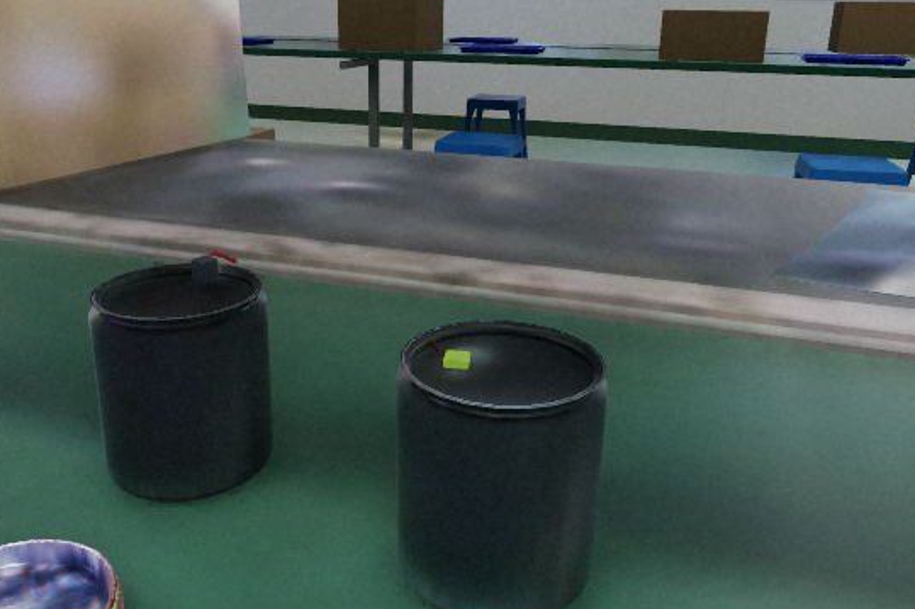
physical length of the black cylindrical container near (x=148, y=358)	0.098 m.
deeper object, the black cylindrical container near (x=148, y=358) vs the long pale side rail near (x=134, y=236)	The long pale side rail.
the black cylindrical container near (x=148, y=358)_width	0.064 m.
